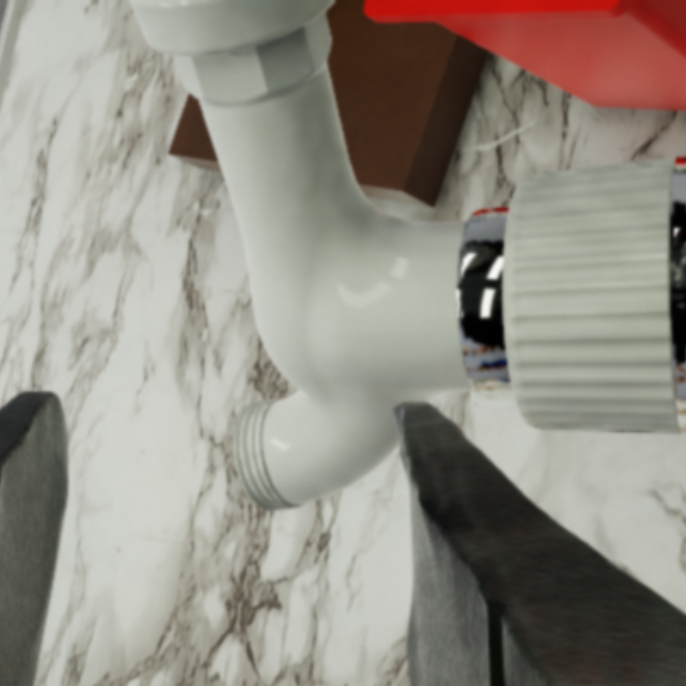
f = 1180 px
Pixel (423, 395) is located 1.8 in from the end effector's fingertips.
Depth-wise, along the approach, pixel (240, 79) lies in front of the fingers by 1.5 in.
The forward distance from the fingertips along the tool axis to pixel (245, 120) is 1.5 in.
